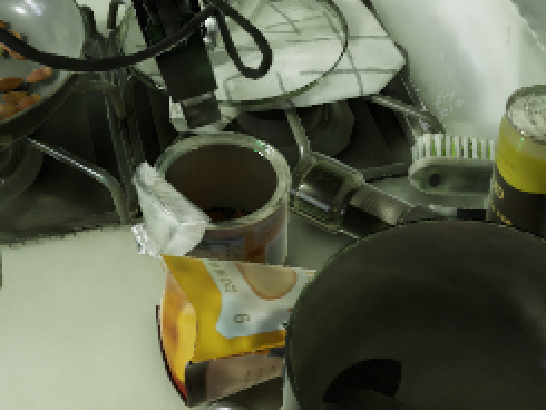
Going straight from the open can @ (186,230) to the grate @ (226,408) covers 109 mm.
In camera coordinates, the scrub brush @ (449,166) has a depth of 783 mm.
In this image, the depth of the white checked towel @ (375,72) is roughly 836 mm.
Measured from the camera, the closer of point (371,108) and the grate @ (226,408) is the grate @ (226,408).
Checking point (121,112) against the drink container @ (520,188), the farther from the camera turns out to be point (121,112).
distance from the scrub brush @ (449,166) to point (232,223) is roughly 168 mm
